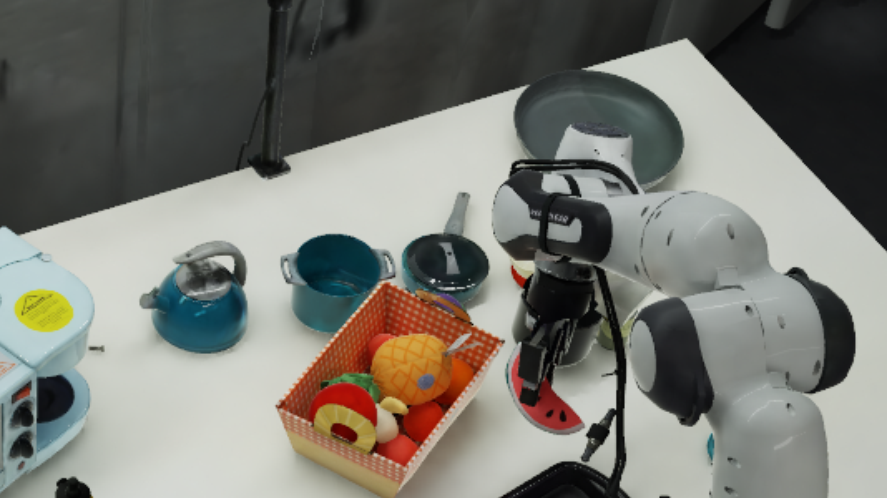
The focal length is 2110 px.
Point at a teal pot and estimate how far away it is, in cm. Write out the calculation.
Pixel: (338, 268)
Endpoints: (292, 310), (363, 241)
Size in pixels = sqrt((363 - 292)**2 + (310 - 241)**2) = 99 px
True size ~ 12.9 cm
Distance = focal length * true size / size in pixels = 2110 * 12.9 / 99 = 274.9 cm
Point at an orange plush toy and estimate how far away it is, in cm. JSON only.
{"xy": [416, 366], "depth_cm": 258.5}
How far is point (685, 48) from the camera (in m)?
3.25
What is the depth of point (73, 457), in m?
2.56
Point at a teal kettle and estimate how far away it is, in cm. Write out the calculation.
Pixel: (216, 334)
Endpoints: (139, 299), (245, 295)
Size in pixels = sqrt((245 - 139)**2 + (299 - 295)**2) = 106 px
True size ~ 13.8 cm
Distance = focal length * true size / size in pixels = 2110 * 13.8 / 106 = 274.7 cm
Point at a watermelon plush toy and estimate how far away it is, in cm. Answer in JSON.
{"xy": [563, 420], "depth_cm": 255.3}
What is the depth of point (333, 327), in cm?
273.4
